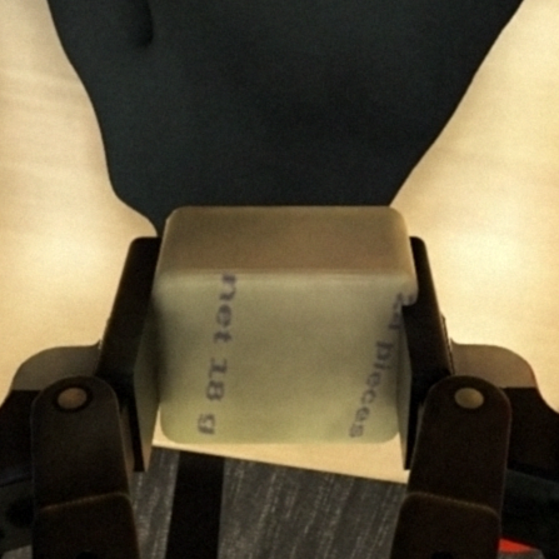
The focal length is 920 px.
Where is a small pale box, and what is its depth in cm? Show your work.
Pixel: (287, 340)
Edge pixels: (155, 325), (399, 325)
Apparent size = 399 − 155 = 244 px
Actual size ≈ 4.0 cm
Depth = focal length × actual size ÷ apparent size = 920 × 4.0 ÷ 244 = 15.1 cm
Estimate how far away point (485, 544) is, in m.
0.104
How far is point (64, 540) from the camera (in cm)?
10.4
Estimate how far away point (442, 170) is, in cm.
25.3
